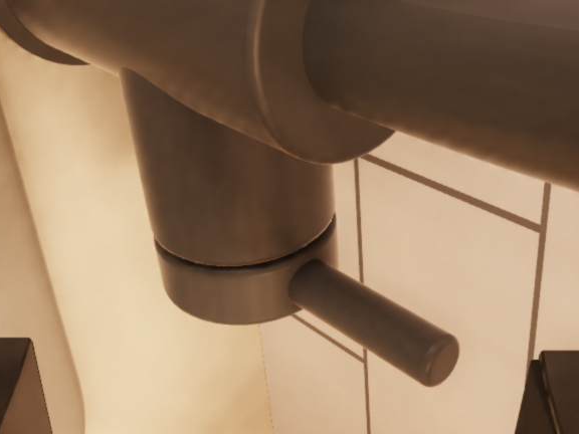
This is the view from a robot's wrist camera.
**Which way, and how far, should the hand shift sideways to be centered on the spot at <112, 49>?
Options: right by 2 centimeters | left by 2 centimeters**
left by 2 centimeters

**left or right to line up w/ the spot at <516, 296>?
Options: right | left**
right

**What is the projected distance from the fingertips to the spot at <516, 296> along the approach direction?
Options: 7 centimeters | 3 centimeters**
3 centimeters

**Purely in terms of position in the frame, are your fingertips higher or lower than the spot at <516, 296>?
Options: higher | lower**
lower

